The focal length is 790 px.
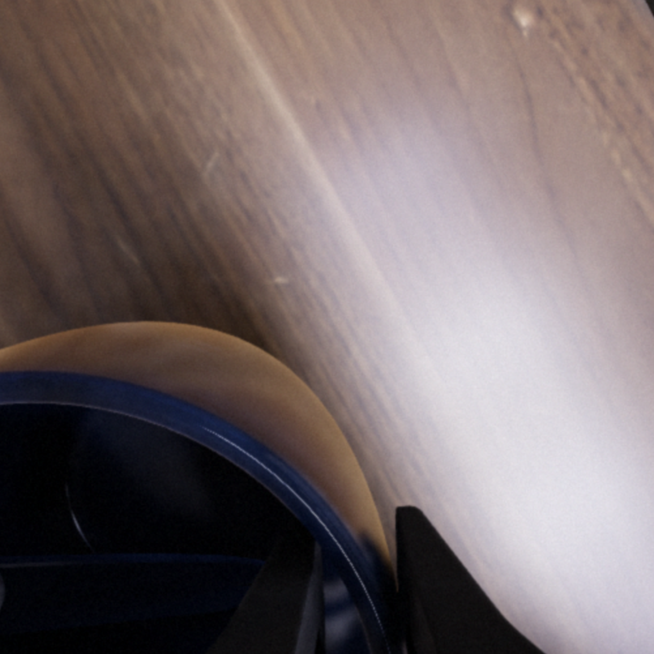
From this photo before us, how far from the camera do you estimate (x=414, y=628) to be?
0.089m

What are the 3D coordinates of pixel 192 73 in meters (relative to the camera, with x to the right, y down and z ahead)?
(-0.040, -0.076, 0.235)

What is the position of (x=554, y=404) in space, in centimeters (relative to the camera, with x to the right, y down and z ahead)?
(7.0, 2.4, 24.5)

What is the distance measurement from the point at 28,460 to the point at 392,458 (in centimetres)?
11.1

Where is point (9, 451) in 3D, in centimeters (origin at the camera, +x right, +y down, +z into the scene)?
(-6.6, 2.6, 16.7)

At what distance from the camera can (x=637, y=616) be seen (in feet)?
0.825

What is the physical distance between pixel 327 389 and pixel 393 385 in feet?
0.067

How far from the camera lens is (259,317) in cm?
24.2

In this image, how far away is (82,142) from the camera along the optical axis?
23.7 cm

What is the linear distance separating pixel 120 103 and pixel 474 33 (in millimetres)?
108

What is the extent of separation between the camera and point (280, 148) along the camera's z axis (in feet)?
0.777

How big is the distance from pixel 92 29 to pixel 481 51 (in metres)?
0.116

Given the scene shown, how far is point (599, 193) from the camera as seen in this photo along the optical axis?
0.781 feet

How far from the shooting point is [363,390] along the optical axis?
24.4cm

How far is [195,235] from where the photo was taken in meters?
0.240

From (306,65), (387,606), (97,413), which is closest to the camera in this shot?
(387,606)

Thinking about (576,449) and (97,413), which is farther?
(576,449)

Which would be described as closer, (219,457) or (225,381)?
(225,381)

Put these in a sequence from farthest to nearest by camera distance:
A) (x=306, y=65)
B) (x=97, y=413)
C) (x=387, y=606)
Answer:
1. (x=306, y=65)
2. (x=97, y=413)
3. (x=387, y=606)

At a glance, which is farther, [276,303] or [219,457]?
[276,303]

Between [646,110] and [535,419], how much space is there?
99 millimetres

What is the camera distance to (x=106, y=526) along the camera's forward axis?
188mm

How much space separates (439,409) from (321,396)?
0.036 meters
